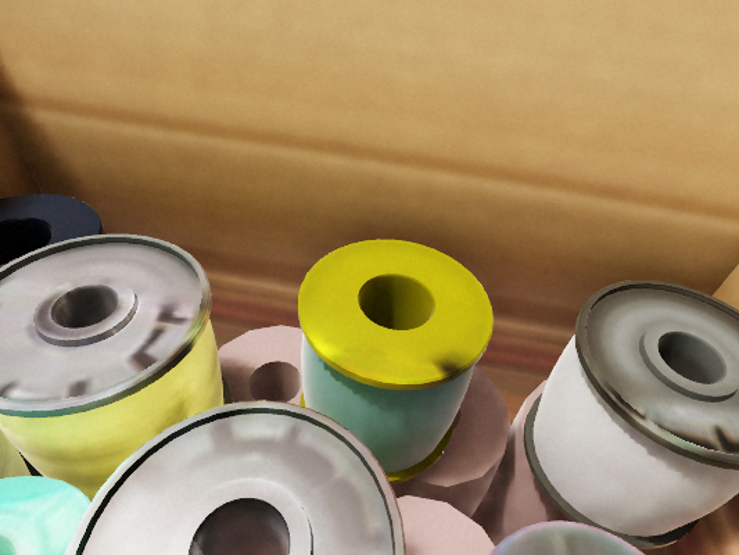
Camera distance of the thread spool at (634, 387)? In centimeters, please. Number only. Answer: 13.5
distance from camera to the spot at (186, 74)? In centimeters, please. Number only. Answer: 15.8
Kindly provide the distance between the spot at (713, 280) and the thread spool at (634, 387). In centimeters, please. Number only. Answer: 7.3
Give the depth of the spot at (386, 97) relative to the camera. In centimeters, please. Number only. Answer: 15.3
